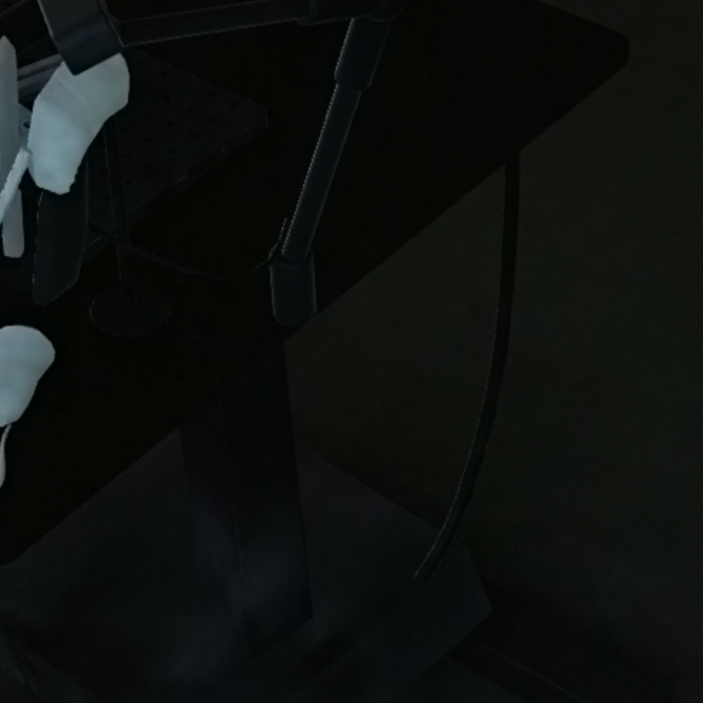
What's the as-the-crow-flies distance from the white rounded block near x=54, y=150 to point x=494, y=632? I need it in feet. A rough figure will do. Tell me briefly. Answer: Roughly 4 feet.
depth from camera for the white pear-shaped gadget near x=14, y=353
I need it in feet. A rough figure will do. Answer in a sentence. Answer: It's roughly 8 feet from the lens.
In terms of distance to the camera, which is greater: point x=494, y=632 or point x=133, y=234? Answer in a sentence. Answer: I think point x=494, y=632.
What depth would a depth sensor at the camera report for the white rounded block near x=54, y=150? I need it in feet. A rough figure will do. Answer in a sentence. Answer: I'd say 7 feet.
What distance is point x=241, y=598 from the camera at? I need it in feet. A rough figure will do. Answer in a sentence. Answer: The depth is 10 feet.
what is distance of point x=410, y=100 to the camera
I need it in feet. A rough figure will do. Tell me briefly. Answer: Estimated at 9 feet.
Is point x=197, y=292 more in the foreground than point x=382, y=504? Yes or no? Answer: Yes.
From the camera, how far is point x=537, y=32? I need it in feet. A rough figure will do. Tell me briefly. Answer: Roughly 9 feet.
